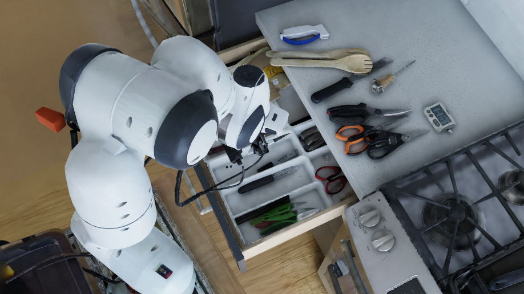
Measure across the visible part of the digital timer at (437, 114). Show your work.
Real size ~ 9.9 cm
Edge pixels: (430, 104), (450, 133)
Apparent size = sqrt((450 - 430)**2 + (133 - 104)**2) = 35 px
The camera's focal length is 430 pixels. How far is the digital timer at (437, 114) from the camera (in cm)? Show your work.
Depth = focal length * real size / apparent size = 430 * 9.9 / 35 = 121.6 cm
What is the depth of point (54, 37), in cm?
233.3
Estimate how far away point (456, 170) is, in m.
1.192
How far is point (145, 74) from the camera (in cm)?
54.1
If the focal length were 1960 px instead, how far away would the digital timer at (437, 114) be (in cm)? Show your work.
Depth = focal length * real size / apparent size = 1960 * 9.9 / 35 = 554.4 cm
